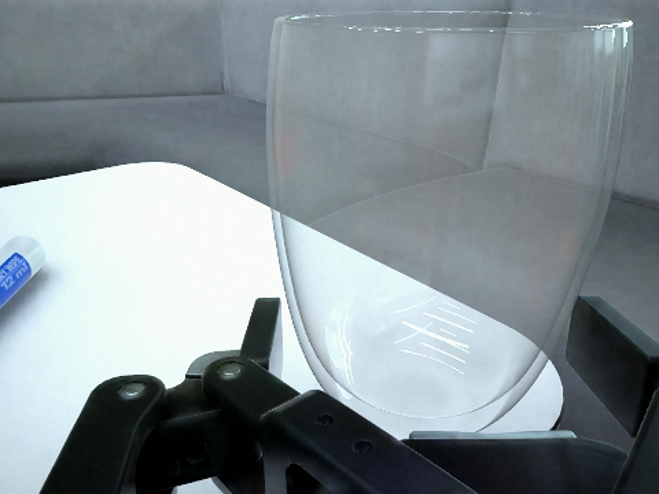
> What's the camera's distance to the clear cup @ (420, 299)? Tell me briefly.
11.1cm.
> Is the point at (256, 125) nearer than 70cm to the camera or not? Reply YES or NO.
NO
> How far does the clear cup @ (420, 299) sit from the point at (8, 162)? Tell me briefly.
Straight line: 145.1cm.
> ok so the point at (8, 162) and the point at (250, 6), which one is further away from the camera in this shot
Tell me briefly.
The point at (250, 6), by depth.
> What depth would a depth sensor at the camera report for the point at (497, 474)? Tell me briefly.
Its depth is about 8.5cm.
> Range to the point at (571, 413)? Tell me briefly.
Around 46.4cm.
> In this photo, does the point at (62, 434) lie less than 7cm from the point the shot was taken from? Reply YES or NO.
NO
